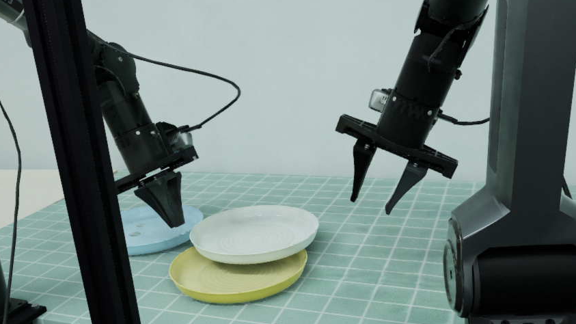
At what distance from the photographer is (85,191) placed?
0.444 meters

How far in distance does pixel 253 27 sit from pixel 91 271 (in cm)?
74.6

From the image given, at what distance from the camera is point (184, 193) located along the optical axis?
43.73 inches

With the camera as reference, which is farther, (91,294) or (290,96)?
(290,96)

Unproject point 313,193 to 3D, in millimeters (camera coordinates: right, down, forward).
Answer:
(48, 61, 1041)

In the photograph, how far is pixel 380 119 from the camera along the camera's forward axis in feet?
2.069

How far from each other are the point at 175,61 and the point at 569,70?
0.983m

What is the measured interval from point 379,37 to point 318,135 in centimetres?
22.7

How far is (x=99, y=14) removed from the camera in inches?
48.84

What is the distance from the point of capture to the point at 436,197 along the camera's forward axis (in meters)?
0.963

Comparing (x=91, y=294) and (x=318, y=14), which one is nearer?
(x=91, y=294)

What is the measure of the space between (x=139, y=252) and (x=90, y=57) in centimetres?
43.2

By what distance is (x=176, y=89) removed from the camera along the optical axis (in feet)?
4.002

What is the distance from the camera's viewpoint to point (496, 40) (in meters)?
0.354

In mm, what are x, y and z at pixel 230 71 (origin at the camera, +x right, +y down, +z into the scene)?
(-120, -188, 1160)

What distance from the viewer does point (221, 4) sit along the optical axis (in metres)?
1.128

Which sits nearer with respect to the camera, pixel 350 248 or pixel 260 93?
pixel 350 248

